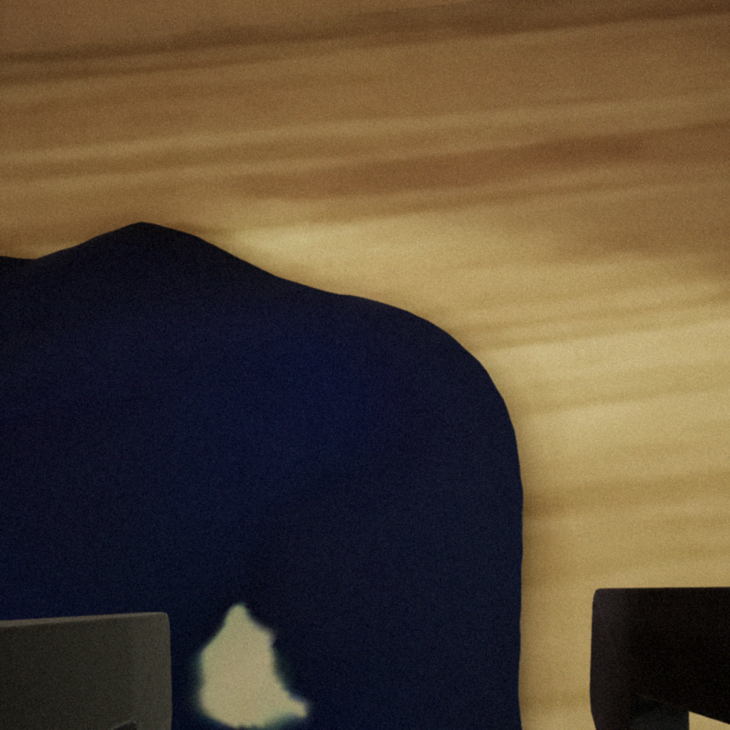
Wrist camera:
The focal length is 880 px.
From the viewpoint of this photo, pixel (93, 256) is 27.0 centimeters away.
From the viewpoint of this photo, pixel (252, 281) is 26.3 centimeters away.
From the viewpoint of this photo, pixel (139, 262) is 26.8 centimeters away.
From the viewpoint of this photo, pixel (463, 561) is 19.4 centimeters away.
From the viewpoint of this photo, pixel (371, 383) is 23.2 centimeters away.
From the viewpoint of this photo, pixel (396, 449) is 21.6 centimeters away.
